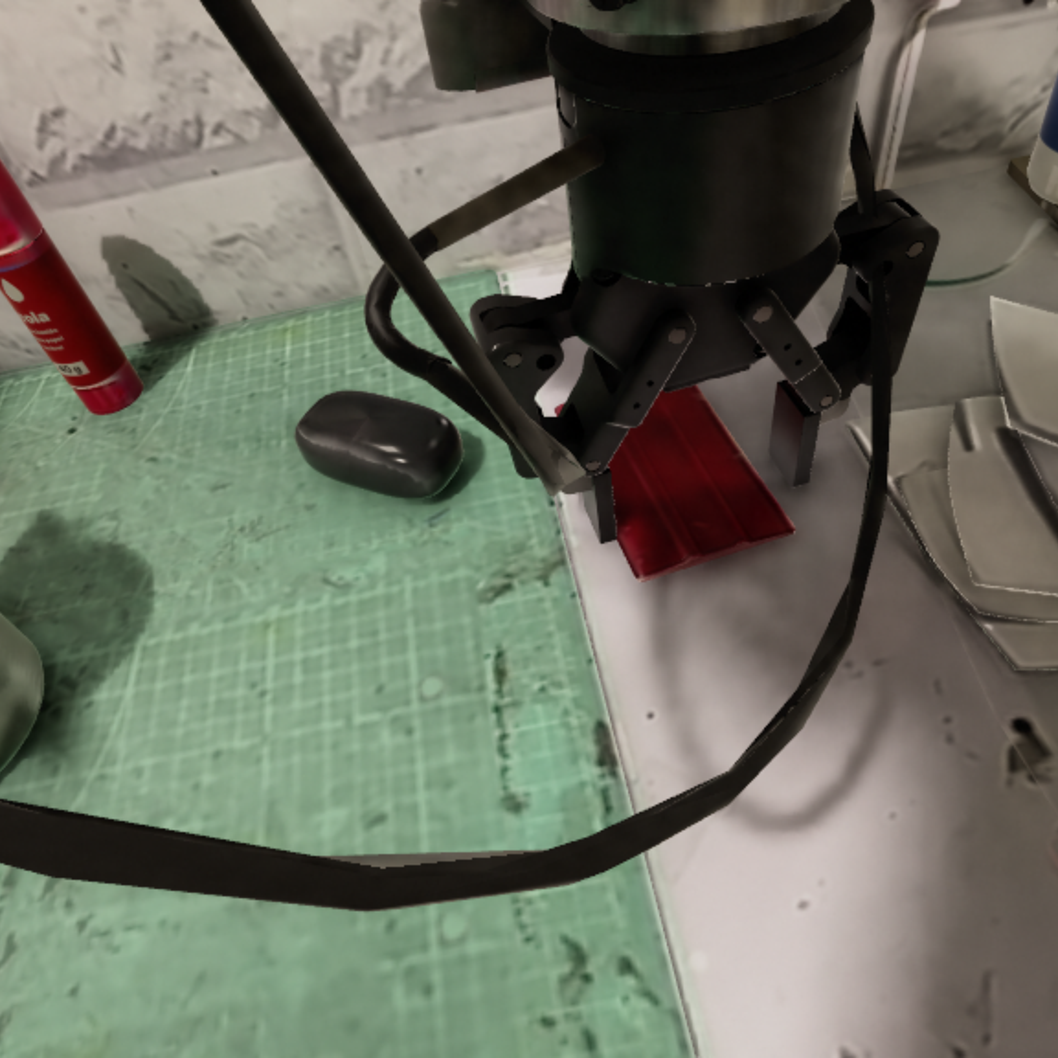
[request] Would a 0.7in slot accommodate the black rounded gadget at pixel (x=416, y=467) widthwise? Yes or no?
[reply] No.
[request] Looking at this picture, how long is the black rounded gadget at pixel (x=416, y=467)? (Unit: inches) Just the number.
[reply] 2.8
